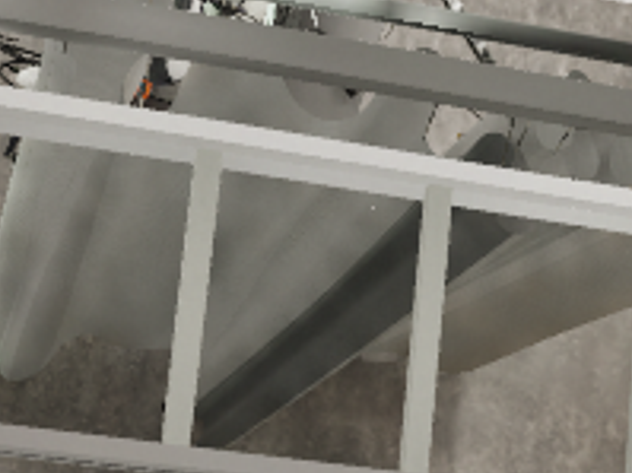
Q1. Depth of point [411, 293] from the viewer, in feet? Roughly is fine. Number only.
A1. 7

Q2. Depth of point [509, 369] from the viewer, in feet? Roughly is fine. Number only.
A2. 15

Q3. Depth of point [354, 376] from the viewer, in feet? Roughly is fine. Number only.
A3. 14

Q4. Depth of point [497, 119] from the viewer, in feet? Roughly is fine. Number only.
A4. 6

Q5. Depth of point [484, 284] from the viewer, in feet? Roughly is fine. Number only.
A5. 10

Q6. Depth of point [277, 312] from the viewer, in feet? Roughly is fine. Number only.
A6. 9

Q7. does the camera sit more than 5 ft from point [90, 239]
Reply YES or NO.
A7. YES

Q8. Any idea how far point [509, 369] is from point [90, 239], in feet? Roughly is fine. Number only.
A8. 7

